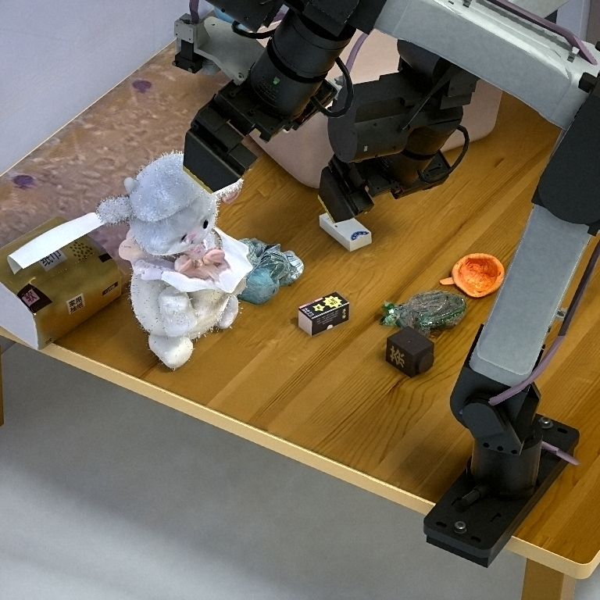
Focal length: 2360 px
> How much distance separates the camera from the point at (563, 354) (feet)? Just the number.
7.8
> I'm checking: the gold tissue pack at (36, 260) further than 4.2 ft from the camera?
yes
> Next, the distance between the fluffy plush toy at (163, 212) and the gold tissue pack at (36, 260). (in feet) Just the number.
0.5
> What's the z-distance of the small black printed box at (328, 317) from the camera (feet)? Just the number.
7.9
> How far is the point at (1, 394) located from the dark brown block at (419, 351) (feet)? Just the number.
1.7
